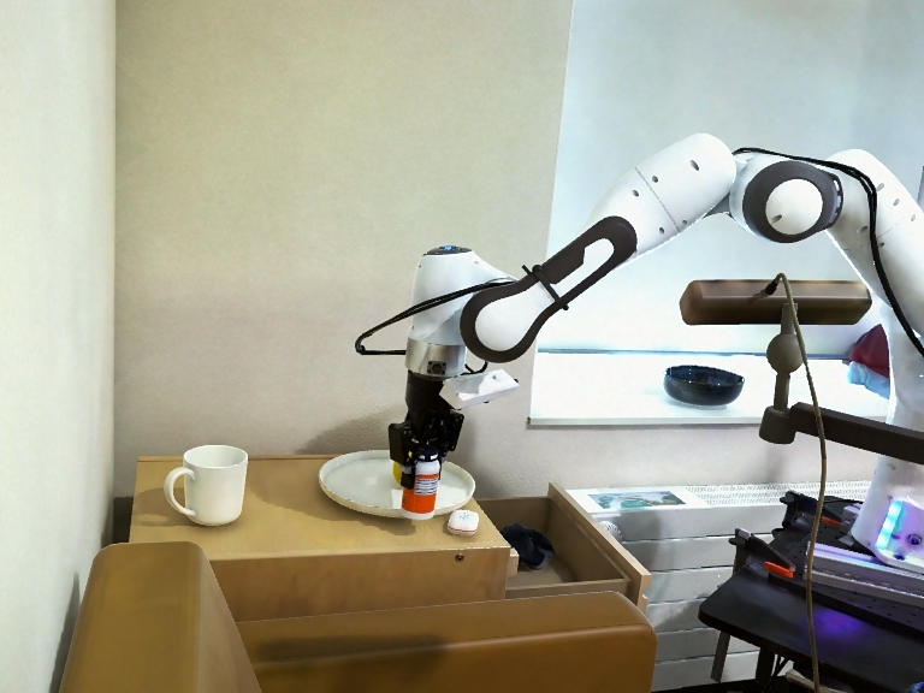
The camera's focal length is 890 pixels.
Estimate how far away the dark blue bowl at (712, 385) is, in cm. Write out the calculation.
Physical span ≈ 17.7 cm
Edge pixels: (663, 385), (743, 385)
Span in the image = 743 - 663 = 80 px
Depth = focal length * physical span / span in the image = 890 * 17.7 / 80 = 196.9 cm
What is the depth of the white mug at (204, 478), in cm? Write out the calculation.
Physical span ≈ 12.1 cm
Edge pixels: (199, 524), (209, 445)
Span in the image = sqrt((209 - 199)^2 + (524 - 445)^2) = 80 px
Depth = focal length * physical span / span in the image = 890 * 12.1 / 80 = 134.6 cm
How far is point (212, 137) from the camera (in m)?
1.537
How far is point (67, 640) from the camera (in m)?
0.903
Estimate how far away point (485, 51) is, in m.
1.643
